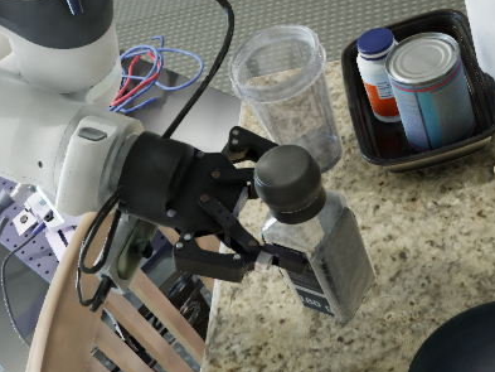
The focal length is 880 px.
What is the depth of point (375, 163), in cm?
93.4
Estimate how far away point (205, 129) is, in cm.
150.2
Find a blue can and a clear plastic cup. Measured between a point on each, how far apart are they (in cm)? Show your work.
Blue can: at (435, 116), depth ≈ 90.9 cm
Clear plastic cup: at (272, 78), depth ≈ 100.1 cm
Difference across the image ≈ 16.4 cm
Depth difference = 100.1 - 90.9 = 9.2 cm
Total distance = √(difference across the image² + depth difference²) = √(16.4² + 9.2²) = 18.8 cm
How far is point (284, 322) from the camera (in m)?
0.903
